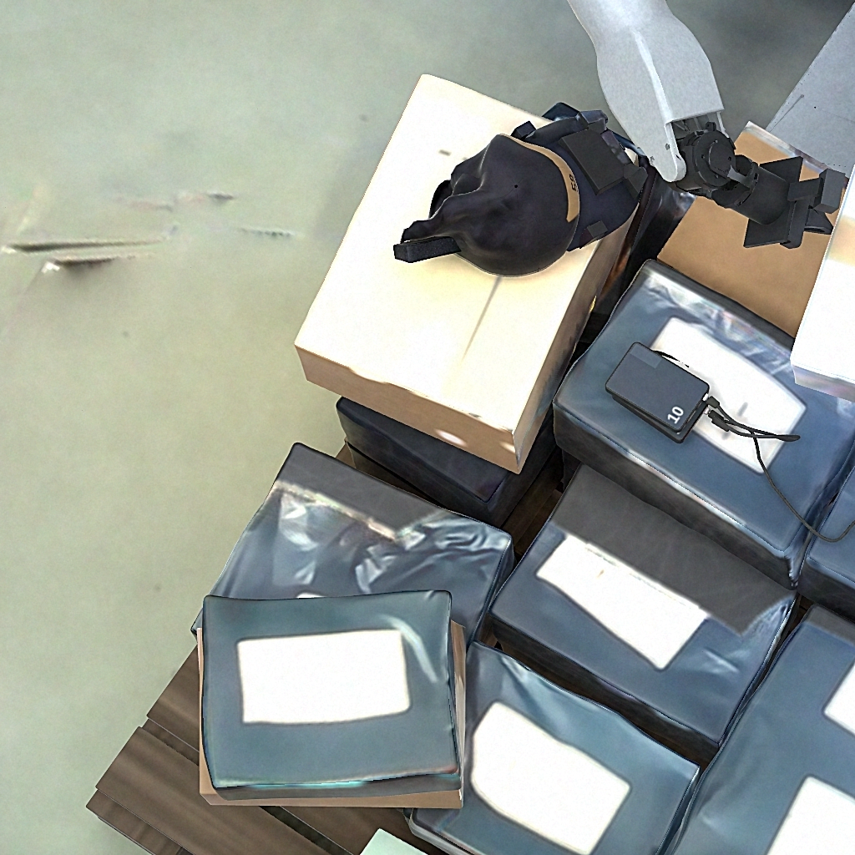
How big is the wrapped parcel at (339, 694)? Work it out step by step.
True span ≈ 31.0 cm
Endpoints: (201, 698), (454, 691)
Span in the image = √((454 - 201)² + (698 - 691)²) = 253 px
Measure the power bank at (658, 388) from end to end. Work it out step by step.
True span ≈ 11.3 cm
Endpoints: (618, 364), (695, 410)
Span in the image = √((695 - 618)² + (410 - 364)²) = 90 px
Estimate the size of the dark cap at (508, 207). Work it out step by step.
True span ≈ 31.9 cm
Endpoints: (407, 262), (623, 146)
Span in the image = √((623 - 407)² + (262 - 146)²) = 245 px
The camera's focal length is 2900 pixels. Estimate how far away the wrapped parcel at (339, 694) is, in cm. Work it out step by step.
Depth = focal length · true span / span in the image = 2900 · 31.0 / 253 = 355.3 cm
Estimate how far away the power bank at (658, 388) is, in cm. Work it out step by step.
Depth = focal length · true span / span in the image = 2900 · 11.3 / 90 = 364.1 cm
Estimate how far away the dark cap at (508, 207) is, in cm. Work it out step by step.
Depth = focal length · true span / span in the image = 2900 · 31.9 / 245 = 377.6 cm
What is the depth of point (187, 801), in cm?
403.3
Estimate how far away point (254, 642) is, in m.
3.559
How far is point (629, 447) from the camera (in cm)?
360.4
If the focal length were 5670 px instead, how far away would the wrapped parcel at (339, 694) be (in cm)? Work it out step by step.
Depth = focal length · true span / span in the image = 5670 · 31.0 / 253 = 694.7 cm
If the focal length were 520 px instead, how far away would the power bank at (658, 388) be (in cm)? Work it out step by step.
Depth = focal length · true span / span in the image = 520 · 11.3 / 90 = 65.3 cm
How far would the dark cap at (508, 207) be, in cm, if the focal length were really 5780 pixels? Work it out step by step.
Depth = focal length · true span / span in the image = 5780 · 31.9 / 245 = 752.6 cm
